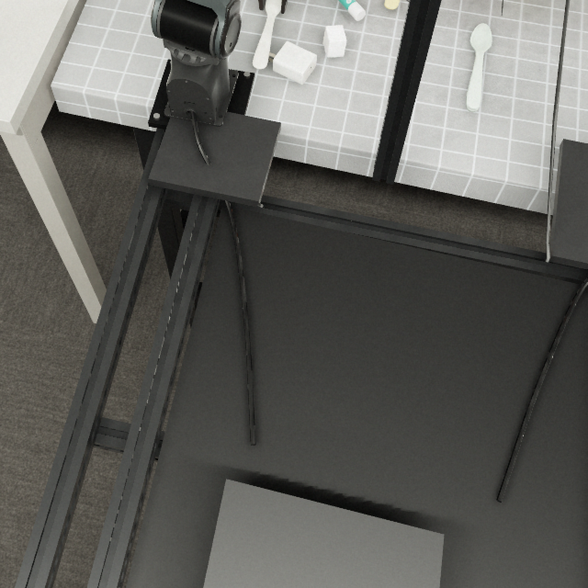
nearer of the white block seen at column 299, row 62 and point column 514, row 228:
The white block seen at column 299, row 62
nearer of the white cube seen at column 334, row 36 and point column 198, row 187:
Point column 198, row 187
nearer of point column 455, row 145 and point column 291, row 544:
Point column 291, row 544
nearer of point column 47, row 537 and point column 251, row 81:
Point column 47, row 537
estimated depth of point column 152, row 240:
100.4 cm
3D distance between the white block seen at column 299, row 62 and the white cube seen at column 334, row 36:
6.9 cm
